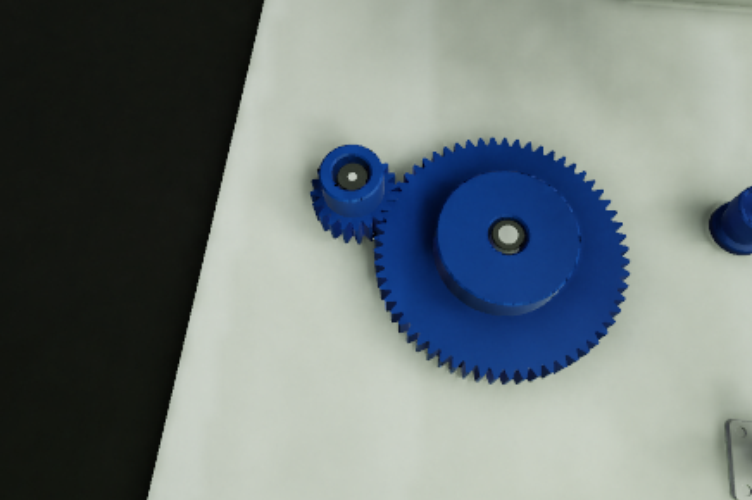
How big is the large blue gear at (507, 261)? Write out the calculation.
Real size ≈ 6.2 cm
Opposite edges: (374, 261), (629, 261)
Size in pixels = 629 − 374 = 255 px
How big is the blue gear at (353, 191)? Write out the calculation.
Real size ≈ 2.4 cm
Opposite edges: (331, 233), (374, 153)
Size in pixels = √((374 − 331)² + (233 − 153)²) = 91 px
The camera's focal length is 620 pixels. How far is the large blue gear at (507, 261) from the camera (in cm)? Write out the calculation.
Distance from the camera = focal length × real size ÷ size in pixels = 620 × 6.2 ÷ 255 = 15.1 cm
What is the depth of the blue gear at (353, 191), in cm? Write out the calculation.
Distance from the camera = focal length × real size ÷ size in pixels = 620 × 2.4 ÷ 91 = 16.4 cm
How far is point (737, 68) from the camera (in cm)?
18.2
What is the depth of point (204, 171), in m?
0.180
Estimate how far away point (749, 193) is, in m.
0.153
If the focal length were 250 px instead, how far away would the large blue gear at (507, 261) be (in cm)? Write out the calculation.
Distance from the camera = focal length × real size ÷ size in pixels = 250 × 6.2 ÷ 255 = 6.1 cm
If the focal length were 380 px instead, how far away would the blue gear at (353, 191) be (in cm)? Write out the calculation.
Distance from the camera = focal length × real size ÷ size in pixels = 380 × 2.4 ÷ 91 = 10.0 cm
